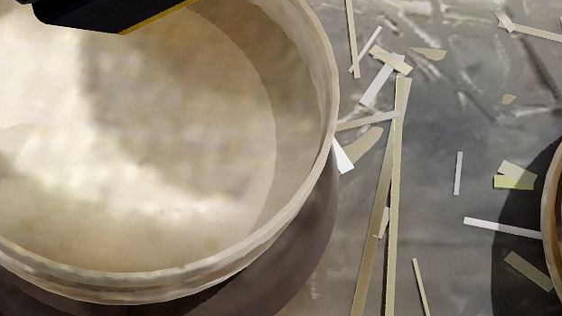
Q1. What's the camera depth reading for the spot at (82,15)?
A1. 0.892 m.

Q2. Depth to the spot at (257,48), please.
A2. 1.016 m.

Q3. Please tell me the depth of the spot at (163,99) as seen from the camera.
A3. 1.005 m.

